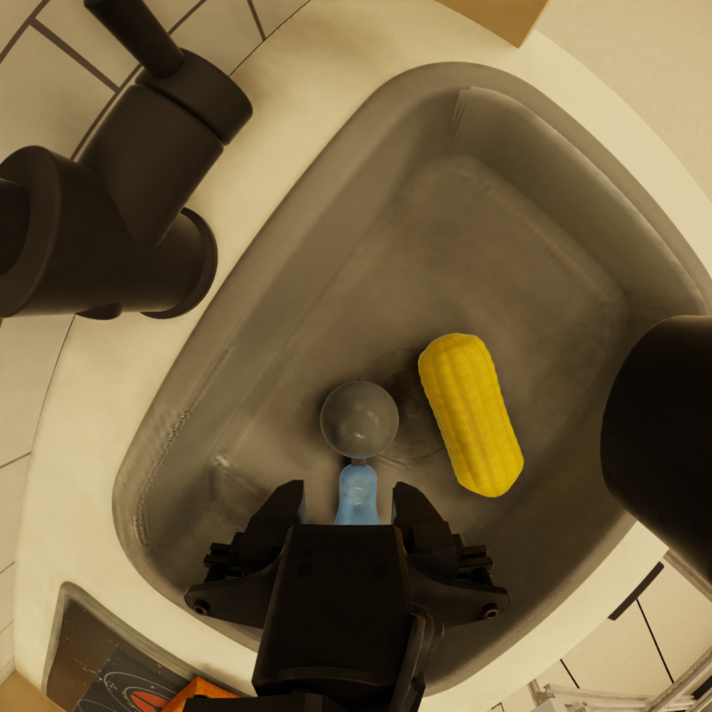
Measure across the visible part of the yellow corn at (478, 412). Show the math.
True size ~ 3.0 cm
Edge pixels: (438, 427), (504, 404)
Apparent size = sqrt((504 - 438)**2 + (427 - 404)**2) = 70 px
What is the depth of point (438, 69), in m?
0.09
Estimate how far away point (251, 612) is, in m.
0.09
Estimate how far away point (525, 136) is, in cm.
10.6
